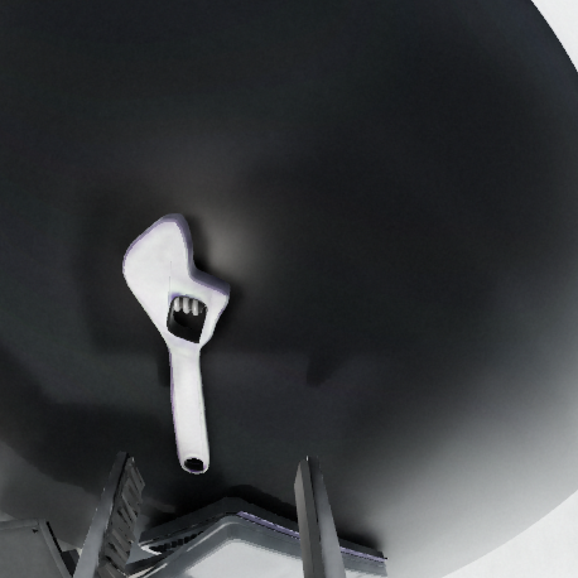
The camera's distance to the silver adjustable wrench at (159, 266) comes out to 11.0 cm.
Checking the spot at pixel (364, 270) against the spot at pixel (144, 235), the farther from the camera turns out to be the spot at pixel (364, 270).
The camera sees the spot at pixel (487, 465) at a depth of 22.1 cm.
Comparing the spot at pixel (326, 54) and the spot at pixel (471, 506), the smaller distance from the camera belongs to the spot at pixel (326, 54).
The estimated depth of the spot at pixel (125, 234) from the camera is 11.2 cm.
